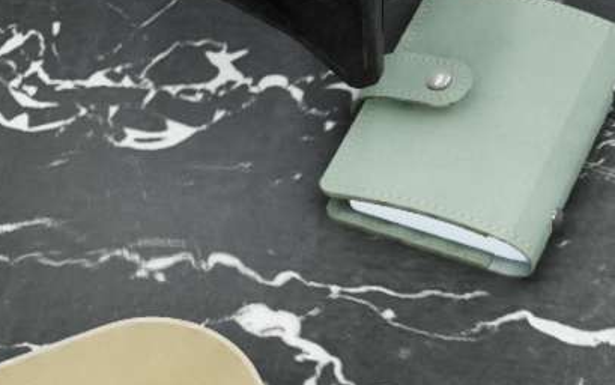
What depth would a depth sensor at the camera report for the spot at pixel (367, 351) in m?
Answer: ~0.709 m.
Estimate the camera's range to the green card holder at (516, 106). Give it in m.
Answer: ~0.745 m.
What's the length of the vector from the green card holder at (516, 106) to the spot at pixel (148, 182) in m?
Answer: ~0.126 m.
